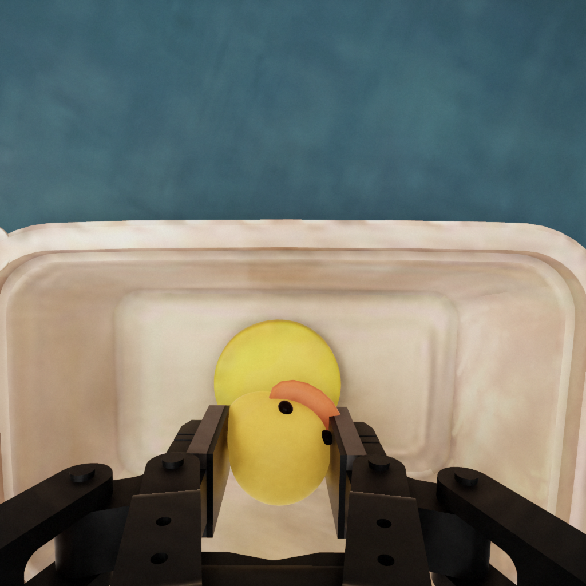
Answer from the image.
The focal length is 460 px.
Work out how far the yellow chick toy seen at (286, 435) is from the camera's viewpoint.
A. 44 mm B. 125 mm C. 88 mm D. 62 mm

B.

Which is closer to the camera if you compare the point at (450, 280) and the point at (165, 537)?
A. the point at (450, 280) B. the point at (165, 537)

B.

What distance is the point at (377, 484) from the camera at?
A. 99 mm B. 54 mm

A.

